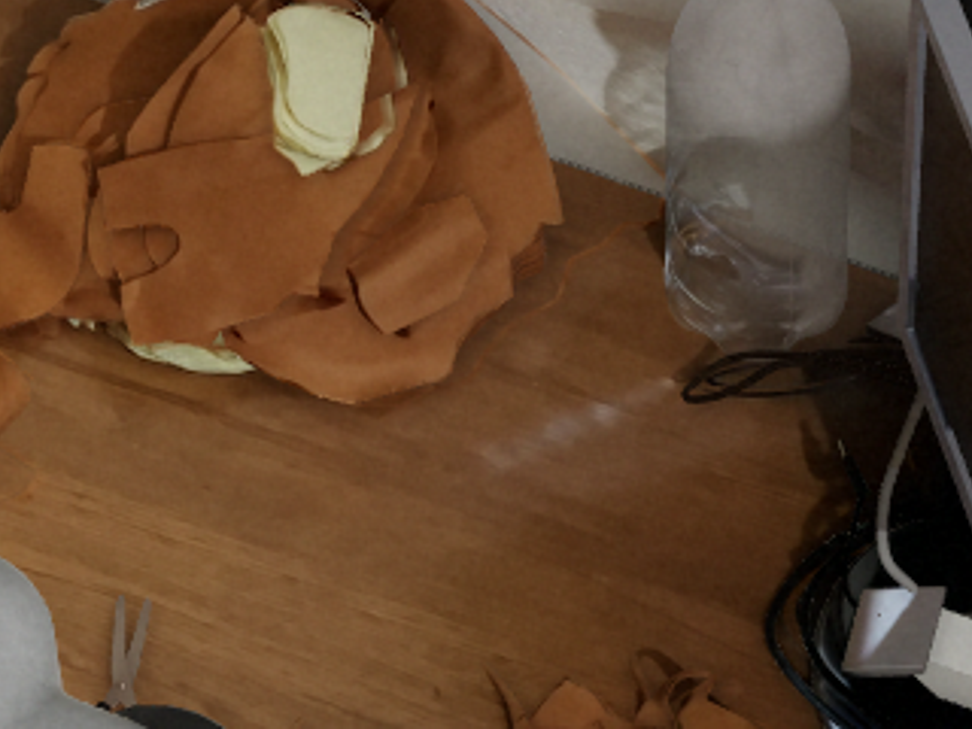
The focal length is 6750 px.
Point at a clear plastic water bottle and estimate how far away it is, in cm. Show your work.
Location: (721, 153)
Edge pixels: (665, 157), (850, 157)
Apparent size = 850 - 665 = 185 px
Physical size ≈ 9.8 cm
Distance from the camera = focal length · physical size / apparent size = 6750 · 9.8 / 185 = 357.6 cm
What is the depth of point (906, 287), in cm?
356.2
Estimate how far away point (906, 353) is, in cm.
360.4
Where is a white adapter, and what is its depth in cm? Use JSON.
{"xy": [915, 630], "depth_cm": 350.5}
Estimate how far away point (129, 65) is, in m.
3.764
